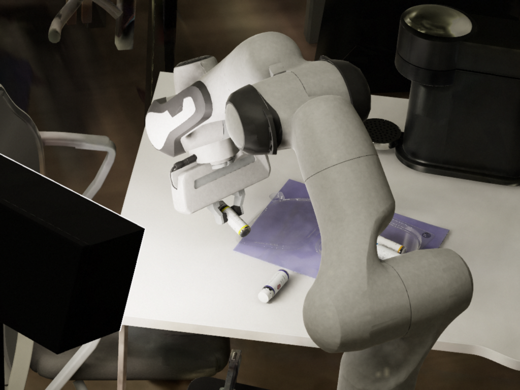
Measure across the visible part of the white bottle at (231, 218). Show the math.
Real span: about 6.6 cm
Opposite edges: (221, 208), (247, 234)
Span in pixels = sqrt((247 - 221)^2 + (234 - 208)^2) = 37 px
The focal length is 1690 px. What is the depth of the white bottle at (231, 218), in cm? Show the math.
Depth = focal length * real span / span in pixels = 1690 * 6.6 / 37 = 301.5 cm
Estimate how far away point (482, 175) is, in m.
3.28
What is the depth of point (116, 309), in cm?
252.3
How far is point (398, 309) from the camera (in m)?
2.28
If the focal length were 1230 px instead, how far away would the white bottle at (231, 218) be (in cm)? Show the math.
Depth = focal length * real span / span in pixels = 1230 * 6.6 / 37 = 219.4 cm
